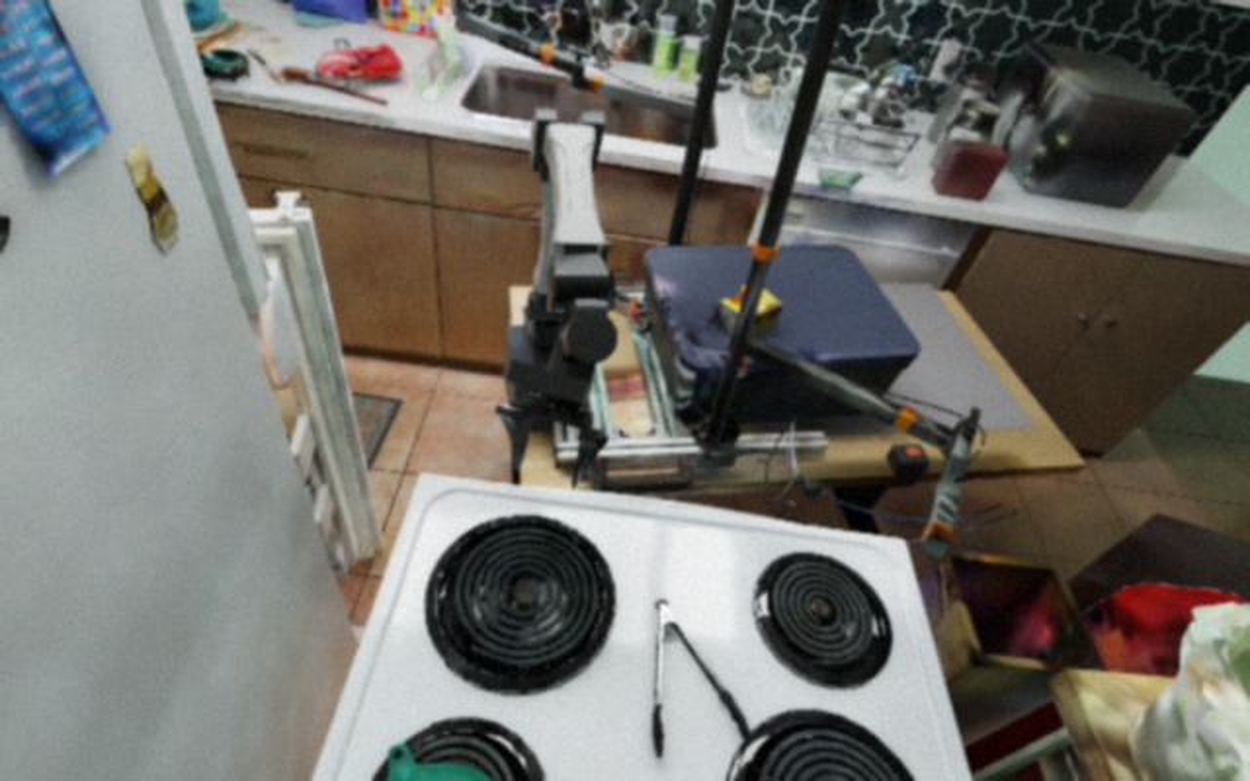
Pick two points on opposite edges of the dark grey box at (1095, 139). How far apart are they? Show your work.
Actual span: about 51.5 cm
Edges: (1006, 75), (1149, 179)
Apparent span = sqrt((1149 - 1006)^2 + (179 - 75)^2) = 177 px
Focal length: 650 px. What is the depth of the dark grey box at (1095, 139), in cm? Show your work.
Depth = focal length * actual span / apparent span = 650 * 51.5 / 177 = 189.1 cm
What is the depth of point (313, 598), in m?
1.23
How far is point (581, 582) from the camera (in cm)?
91.0
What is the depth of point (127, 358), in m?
0.63
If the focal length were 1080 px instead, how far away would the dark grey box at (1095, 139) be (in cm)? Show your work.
Depth = focal length * actual span / apparent span = 1080 * 51.5 / 177 = 314.2 cm
